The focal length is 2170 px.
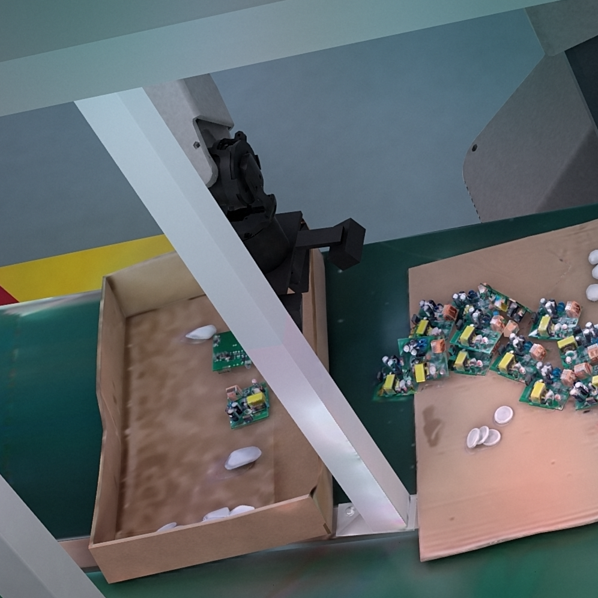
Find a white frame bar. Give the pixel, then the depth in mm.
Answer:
(185,221), 1794 mm

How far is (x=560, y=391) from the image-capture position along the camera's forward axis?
2.17m

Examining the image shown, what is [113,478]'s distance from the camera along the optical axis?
2.30 metres

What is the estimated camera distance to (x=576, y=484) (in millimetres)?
2097

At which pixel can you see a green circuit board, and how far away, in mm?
(520, 359), 2214 mm

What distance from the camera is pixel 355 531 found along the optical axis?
2.17m

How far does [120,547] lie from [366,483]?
27.7 centimetres

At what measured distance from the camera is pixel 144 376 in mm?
2409

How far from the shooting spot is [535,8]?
2.32 meters

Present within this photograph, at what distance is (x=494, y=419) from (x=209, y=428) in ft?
1.07

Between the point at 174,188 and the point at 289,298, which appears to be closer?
the point at 174,188

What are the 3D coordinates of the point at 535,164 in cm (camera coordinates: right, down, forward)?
(30.9, -17.6, 283.3)

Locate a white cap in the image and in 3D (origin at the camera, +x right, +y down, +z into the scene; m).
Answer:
(242, 459), at (-0.059, 0.168, 2.265)

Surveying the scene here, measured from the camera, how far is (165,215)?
5.876ft

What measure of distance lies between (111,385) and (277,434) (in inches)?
8.22

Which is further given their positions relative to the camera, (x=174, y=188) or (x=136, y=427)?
(x=136, y=427)

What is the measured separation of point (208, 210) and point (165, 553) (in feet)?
1.70

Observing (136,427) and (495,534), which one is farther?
(136,427)

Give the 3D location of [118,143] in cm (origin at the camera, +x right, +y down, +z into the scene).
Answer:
(-14.4, -12.4, 172.4)

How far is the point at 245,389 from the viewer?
2.33m
